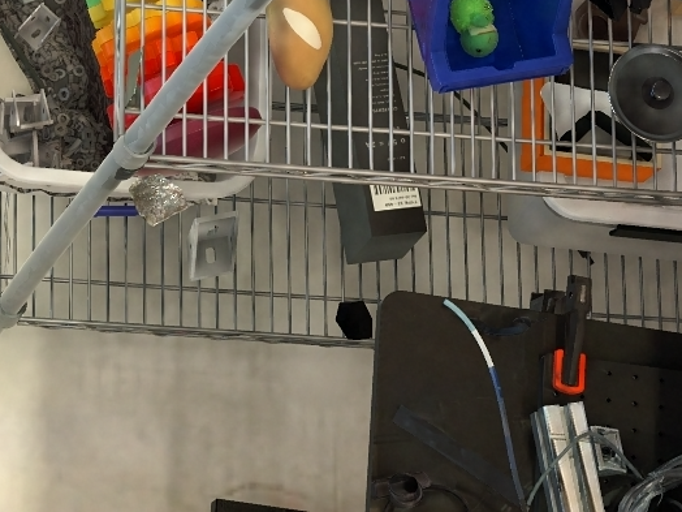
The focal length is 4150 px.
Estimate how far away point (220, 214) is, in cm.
440.7
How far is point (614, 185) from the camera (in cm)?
392.7
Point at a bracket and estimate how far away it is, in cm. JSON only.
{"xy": [221, 239], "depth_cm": 444.2}
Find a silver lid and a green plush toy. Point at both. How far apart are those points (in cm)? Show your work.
Silver lid: pixel (672, 104), depth ≈ 395.8 cm
Green plush toy: pixel (470, 20), depth ≈ 389.6 cm
Difference in the image plane ≈ 21.3 cm
Depth difference = 395.8 − 389.6 = 6.2 cm
Total distance = √(difference in the image plane² + depth difference²) = √(21.3² + 6.2²) = 22.2 cm
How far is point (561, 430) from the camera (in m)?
3.75
